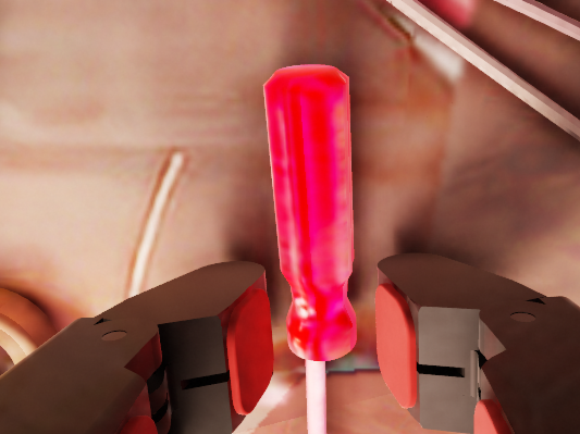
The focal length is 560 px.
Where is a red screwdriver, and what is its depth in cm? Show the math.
Pixel: (319, 252)
Opposite edges: (278, 250), (353, 248)
Apparent size = sqrt((353 - 278)^2 + (250 - 248)^2) = 75 px
True size ≈ 2.3 cm
Depth = focal length * true size / apparent size = 560 * 2.3 / 75 = 17.2 cm
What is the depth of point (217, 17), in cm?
17.5
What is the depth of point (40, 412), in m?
0.108
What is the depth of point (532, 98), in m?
0.177
